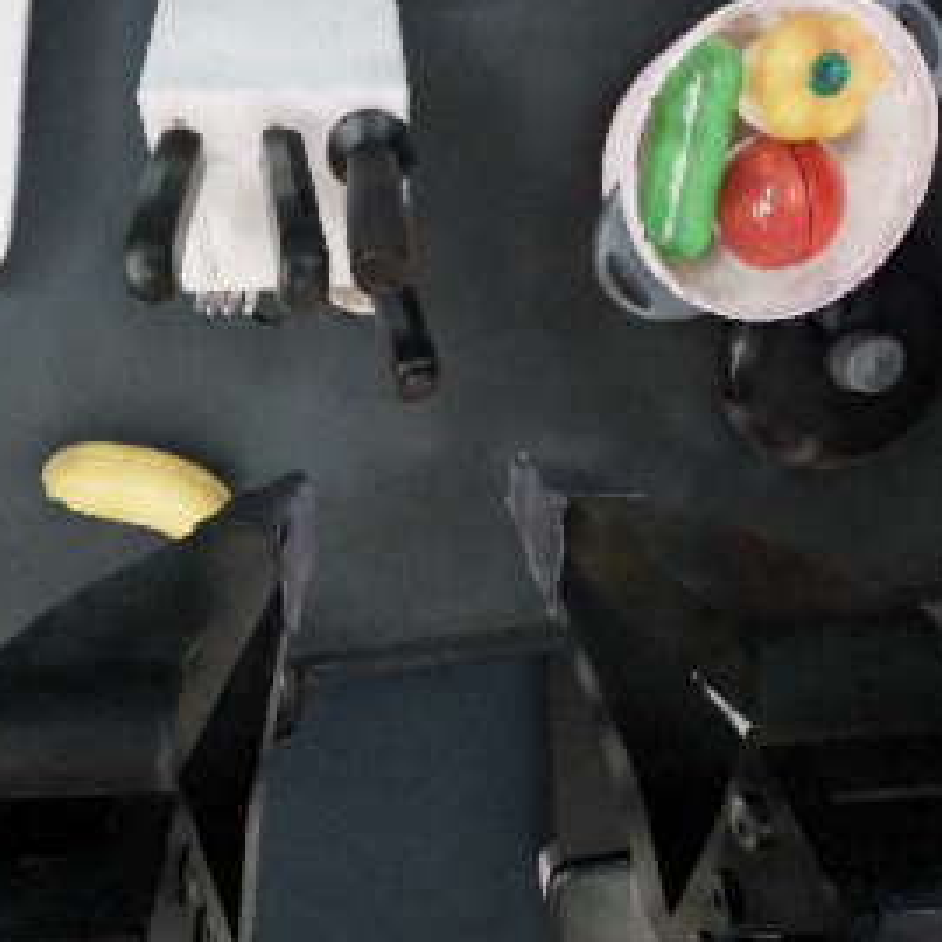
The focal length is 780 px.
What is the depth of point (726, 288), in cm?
34.7
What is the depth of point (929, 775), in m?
0.07
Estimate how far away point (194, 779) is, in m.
0.10
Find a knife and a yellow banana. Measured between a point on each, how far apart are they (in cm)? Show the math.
Knife: pixel (397, 316), depth ≈ 21.1 cm
Yellow banana: pixel (176, 481), depth ≈ 34.0 cm
Gap in the image plane ≈ 10.9 cm
Depth gap = 34.0 − 21.1 = 12.9 cm
Total distance = √(gap in the image plane² + depth gap²) = √(10.9² + 12.9²) = 16.9 cm
